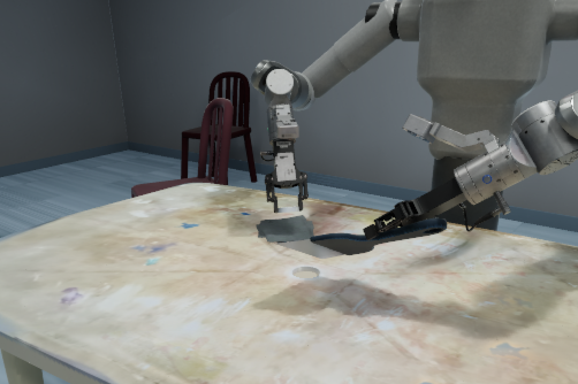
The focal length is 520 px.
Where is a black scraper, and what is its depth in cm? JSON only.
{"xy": [326, 247], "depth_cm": 82.9}
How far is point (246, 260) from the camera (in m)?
1.00
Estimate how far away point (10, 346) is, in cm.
78.4
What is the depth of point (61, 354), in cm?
72.4
